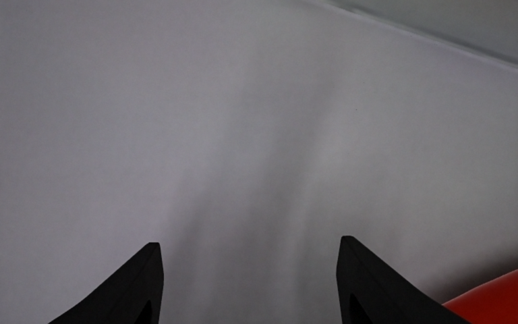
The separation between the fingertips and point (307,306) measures 4 inches.
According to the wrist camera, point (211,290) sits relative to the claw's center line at 3 inches down.
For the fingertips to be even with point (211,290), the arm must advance 2 inches.
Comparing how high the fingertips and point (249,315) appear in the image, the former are higher.
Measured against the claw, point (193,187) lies left.
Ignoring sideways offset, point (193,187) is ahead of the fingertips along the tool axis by 3 inches.
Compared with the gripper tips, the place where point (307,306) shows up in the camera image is lower.
